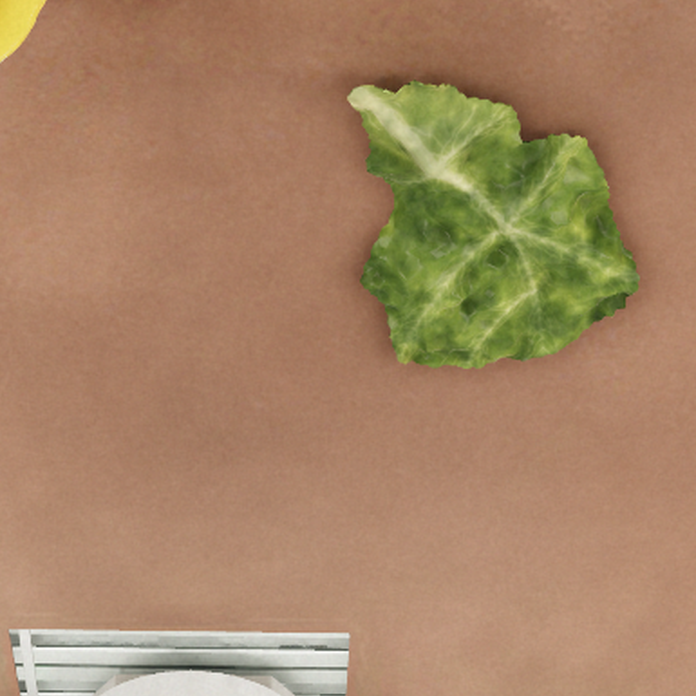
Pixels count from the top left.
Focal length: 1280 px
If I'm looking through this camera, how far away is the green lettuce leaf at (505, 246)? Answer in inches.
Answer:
22.6 inches
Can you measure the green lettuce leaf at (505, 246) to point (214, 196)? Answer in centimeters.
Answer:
13.0 centimeters
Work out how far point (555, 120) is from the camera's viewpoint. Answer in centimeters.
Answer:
55.2 centimeters
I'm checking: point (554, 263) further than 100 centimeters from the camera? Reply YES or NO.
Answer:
NO
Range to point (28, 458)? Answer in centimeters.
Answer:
64.5 centimeters
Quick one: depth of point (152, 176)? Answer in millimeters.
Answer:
560 millimeters
